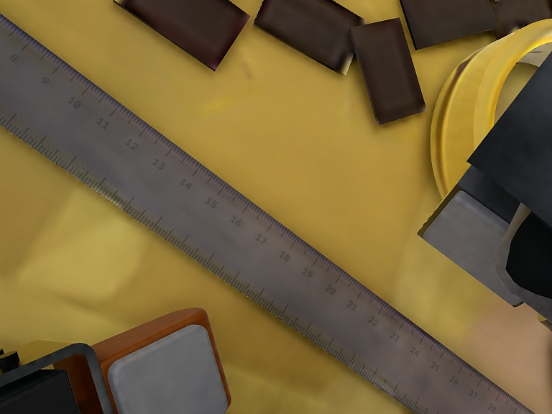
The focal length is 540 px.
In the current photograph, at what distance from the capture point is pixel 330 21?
0.192 meters

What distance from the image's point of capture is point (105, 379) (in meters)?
0.111

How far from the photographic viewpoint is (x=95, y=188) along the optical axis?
16.4 centimetres

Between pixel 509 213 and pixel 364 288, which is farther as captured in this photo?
pixel 364 288

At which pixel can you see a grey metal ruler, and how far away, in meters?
(272, 279), 0.178 meters

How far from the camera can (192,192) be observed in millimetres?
173

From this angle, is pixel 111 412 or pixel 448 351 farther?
pixel 448 351

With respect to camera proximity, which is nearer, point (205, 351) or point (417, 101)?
point (205, 351)

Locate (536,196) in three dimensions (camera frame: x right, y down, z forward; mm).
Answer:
(8, 0, 17)

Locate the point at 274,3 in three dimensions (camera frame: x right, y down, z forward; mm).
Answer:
(0, -70, 186)

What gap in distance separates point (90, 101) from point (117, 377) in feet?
0.293

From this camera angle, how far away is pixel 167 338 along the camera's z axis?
0.393 feet

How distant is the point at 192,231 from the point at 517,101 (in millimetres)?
154

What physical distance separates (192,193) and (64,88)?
4.8cm

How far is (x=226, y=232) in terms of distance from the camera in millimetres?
175

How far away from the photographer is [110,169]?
166 millimetres

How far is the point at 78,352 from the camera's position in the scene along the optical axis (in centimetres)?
10.9

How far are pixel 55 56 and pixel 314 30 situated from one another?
0.277ft
